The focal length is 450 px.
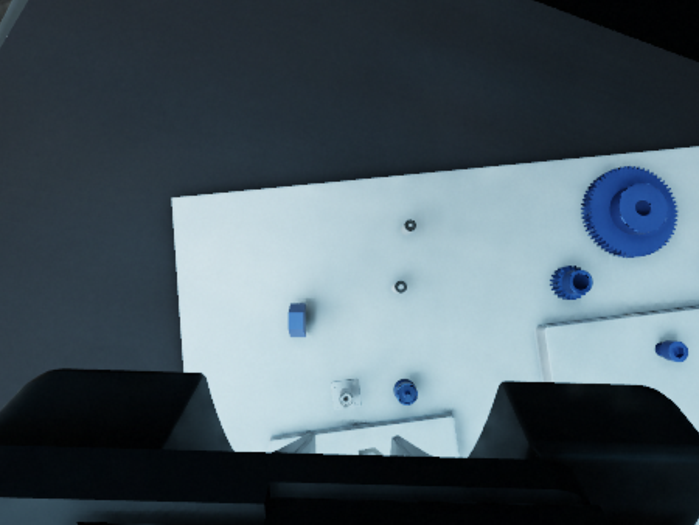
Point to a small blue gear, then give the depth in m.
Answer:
(572, 275), 0.281 m

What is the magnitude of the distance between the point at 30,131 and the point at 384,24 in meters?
0.26

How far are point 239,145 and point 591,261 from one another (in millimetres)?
254

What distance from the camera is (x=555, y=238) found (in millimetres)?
304

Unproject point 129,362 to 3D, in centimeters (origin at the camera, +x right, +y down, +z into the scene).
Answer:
(-14.2, 6.5, 30.0)

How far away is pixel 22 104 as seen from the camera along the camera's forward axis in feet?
1.03

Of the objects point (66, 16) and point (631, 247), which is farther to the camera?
point (66, 16)

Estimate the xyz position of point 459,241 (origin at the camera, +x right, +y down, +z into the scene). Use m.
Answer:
(0.074, -0.014, 0.303)

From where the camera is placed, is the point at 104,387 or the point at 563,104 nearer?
the point at 104,387

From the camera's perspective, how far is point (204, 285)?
299 millimetres

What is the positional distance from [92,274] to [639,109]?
40.0 centimetres

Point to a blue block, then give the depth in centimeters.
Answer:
[295, 316], 27.2 centimeters

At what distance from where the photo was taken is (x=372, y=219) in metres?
0.30

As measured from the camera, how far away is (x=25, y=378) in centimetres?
29.8

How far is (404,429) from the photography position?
0.930ft

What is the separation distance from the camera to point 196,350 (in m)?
0.29

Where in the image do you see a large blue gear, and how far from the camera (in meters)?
(619, 222), 0.290 meters

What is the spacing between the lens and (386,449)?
282 millimetres

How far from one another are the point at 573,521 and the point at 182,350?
0.29m

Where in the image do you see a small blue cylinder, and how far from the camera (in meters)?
(681,354), 0.272 meters

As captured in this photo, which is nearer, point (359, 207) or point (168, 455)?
point (168, 455)
